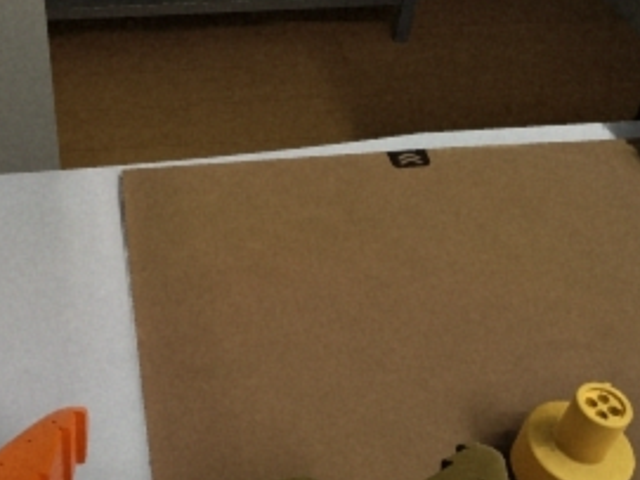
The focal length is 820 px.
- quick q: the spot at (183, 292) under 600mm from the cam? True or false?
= true
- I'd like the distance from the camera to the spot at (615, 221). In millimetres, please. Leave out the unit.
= 305
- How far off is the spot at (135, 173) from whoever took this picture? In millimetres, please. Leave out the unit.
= 286
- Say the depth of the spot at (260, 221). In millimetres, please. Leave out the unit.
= 279
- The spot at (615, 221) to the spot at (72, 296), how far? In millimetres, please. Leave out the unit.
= 185
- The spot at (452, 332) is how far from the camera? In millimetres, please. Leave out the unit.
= 258
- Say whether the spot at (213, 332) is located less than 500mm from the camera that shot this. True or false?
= true
